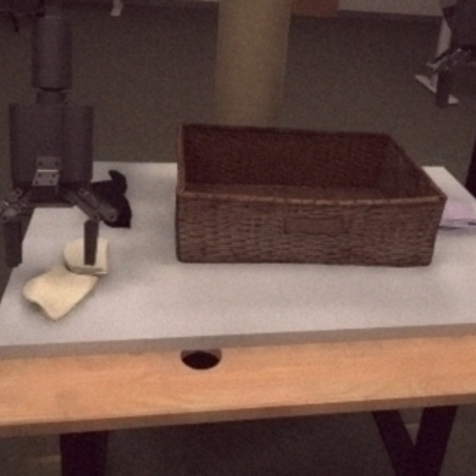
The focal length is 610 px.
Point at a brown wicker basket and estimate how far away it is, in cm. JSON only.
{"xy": [308, 180], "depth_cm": 111.9}
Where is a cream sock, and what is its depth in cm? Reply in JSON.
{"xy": [60, 299], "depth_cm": 75.1}
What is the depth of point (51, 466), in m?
1.238
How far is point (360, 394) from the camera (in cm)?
69.9
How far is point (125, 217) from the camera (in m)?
0.934
